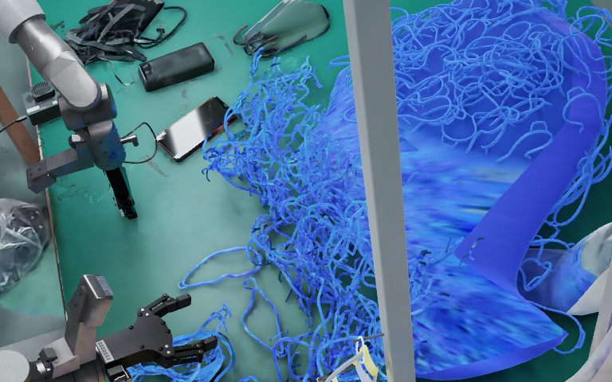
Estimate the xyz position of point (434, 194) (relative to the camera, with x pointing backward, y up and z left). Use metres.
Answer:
(-1.539, -0.006, -0.205)

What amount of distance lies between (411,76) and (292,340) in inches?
22.24

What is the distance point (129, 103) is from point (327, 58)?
416 mm

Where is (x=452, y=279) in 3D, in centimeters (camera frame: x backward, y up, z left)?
(-145.9, -13.4, -22.1)

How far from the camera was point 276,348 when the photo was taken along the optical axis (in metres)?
1.574

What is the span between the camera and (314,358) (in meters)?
1.503

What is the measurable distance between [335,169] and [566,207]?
0.419 metres

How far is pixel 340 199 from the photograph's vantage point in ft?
5.095

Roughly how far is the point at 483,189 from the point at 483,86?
18.2cm

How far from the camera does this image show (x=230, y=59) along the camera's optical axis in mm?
2017

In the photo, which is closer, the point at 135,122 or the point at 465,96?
the point at 465,96

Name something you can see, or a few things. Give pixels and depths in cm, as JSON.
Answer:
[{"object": "yellow strip", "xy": [374, 371], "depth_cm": 114.8}, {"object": "black power bank", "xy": [179, 67], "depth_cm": 197.9}]

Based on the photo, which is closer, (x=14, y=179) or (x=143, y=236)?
(x=143, y=236)

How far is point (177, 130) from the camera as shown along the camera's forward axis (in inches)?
74.52

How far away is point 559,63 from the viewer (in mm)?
1632

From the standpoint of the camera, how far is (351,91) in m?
1.821

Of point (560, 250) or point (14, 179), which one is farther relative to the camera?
point (14, 179)

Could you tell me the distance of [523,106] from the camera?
5.231 ft
